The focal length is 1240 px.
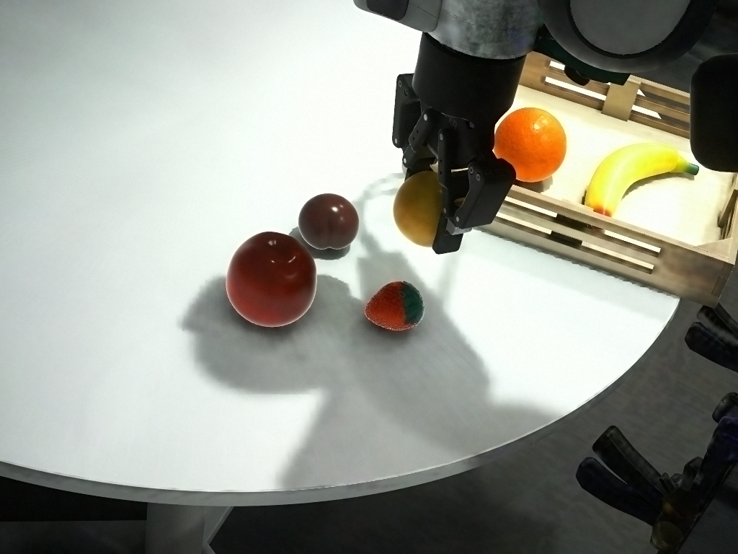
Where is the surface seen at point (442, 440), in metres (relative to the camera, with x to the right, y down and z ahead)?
(0.057, 0.125, 0.950)

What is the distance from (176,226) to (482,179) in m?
0.342

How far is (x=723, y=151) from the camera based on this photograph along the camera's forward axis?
0.307 metres

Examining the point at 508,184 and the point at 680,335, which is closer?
the point at 508,184

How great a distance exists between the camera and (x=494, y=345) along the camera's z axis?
1042 millimetres

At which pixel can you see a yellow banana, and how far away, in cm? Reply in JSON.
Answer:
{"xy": [627, 160], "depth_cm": 121.8}

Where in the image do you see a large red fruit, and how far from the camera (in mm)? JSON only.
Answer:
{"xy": [261, 278], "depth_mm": 973}

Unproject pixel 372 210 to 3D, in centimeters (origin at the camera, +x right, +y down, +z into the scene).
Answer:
(0.3, -6.3, 116.0)

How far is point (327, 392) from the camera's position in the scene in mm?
969

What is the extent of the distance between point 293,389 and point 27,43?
1.797 ft

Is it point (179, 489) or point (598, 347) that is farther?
point (598, 347)

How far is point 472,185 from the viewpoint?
0.876m

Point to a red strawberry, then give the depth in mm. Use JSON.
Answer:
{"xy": [408, 309], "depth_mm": 1012}

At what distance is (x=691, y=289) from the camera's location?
3.689 feet

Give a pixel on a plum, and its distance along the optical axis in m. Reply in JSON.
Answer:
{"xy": [333, 212], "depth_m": 1.074}

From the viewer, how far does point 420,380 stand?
0.996 meters

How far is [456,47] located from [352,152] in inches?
16.14

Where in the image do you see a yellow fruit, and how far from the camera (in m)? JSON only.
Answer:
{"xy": [419, 226], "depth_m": 0.938}

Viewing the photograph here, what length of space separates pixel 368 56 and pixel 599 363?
1.637 feet

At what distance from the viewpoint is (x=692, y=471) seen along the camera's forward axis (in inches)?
39.36

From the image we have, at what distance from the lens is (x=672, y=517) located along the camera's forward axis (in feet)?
2.956

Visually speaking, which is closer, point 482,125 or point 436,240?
point 482,125
